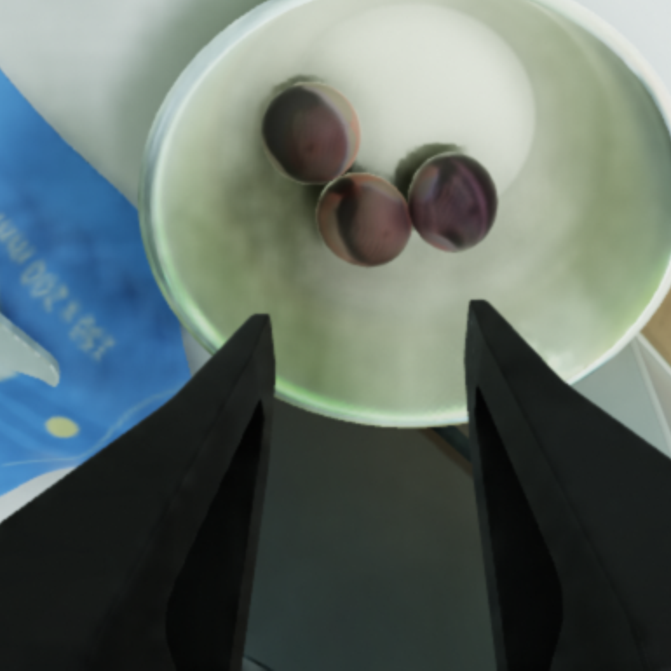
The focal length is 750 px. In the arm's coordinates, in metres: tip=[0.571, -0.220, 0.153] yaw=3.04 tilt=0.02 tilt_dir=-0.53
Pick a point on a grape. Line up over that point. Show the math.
Grape: at (445, 206)
Where the gripper would land: (378, 109)
Gap right in the picture ~ 0.017 m
Gap up in the picture ~ -0.016 m
Picture right, in the arm's axes = (cos(yaw), sin(yaw)) = (cos(3.04), sin(3.04)) = (-0.995, 0.101)
Picture up, in the arm's axes = (-sin(yaw), cos(yaw)) = (-0.101, -0.995)
Move = gap right * picture right + gap up * picture up = 0.017 * (-0.995, 0.101) + (-0.016) * (-0.101, -0.995) = (-0.015, 0.018) m
Goal = tip + move = (0.571, -0.220) + (-0.015, 0.018) = (0.556, -0.202) m
Length of the move = sqrt((-0.015)**2 + 0.018**2) = 0.023 m
Lined up before the move (within 0.02 m)? 0.023 >= 0.02, so no
